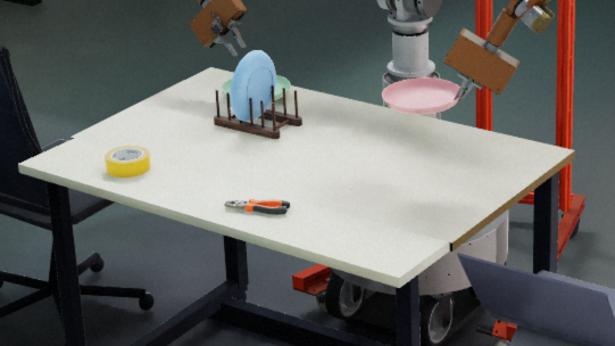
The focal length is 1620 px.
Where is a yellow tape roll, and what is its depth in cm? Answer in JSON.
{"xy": [129, 157], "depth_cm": 415.4}
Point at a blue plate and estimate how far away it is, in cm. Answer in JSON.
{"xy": [260, 77], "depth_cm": 430.6}
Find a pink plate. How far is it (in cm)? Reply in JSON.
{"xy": [417, 96], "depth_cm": 395.4}
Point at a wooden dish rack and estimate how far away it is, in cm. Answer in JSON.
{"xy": [292, 118], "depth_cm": 433.8}
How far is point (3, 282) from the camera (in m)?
5.19
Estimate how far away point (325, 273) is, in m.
4.96
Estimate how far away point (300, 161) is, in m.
4.13
